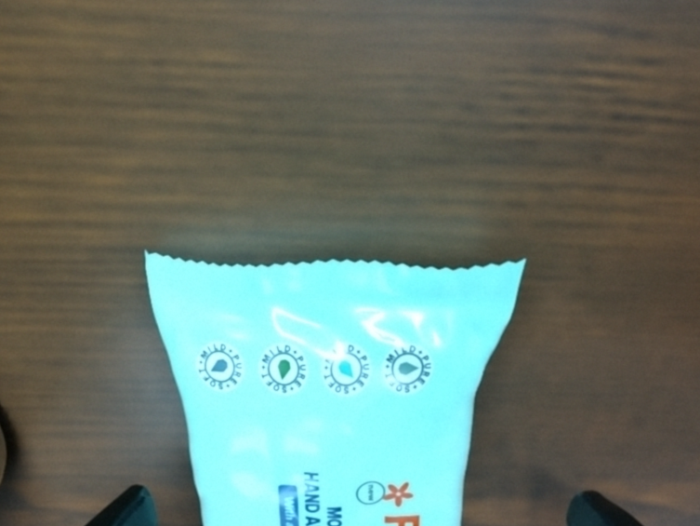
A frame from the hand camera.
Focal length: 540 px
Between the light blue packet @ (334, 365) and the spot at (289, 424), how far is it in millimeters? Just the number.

17

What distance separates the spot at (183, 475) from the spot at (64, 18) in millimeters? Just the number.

123

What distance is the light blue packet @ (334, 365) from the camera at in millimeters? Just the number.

115

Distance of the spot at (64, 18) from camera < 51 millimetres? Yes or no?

no

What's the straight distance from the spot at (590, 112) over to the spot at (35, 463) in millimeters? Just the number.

174

